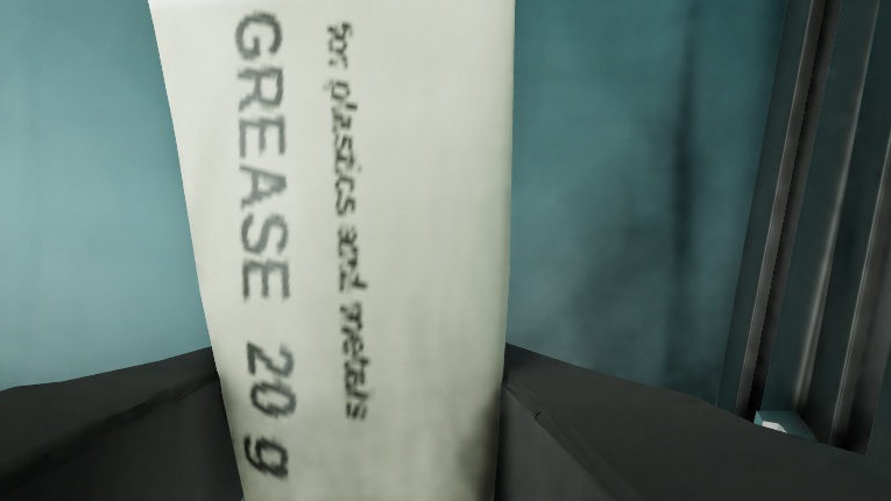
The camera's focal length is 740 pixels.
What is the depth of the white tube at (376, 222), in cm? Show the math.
Physical size: about 2.7 cm
Opposite edges: (191, 236), (511, 213)
Apparent size = sqrt((511 - 191)^2 + (236 - 213)^2) = 321 px
Depth = focal length * physical size / apparent size = 740 * 2.7 / 321 = 6.2 cm
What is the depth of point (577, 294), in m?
0.11
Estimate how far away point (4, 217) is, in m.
0.10
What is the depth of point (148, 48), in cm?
9.7
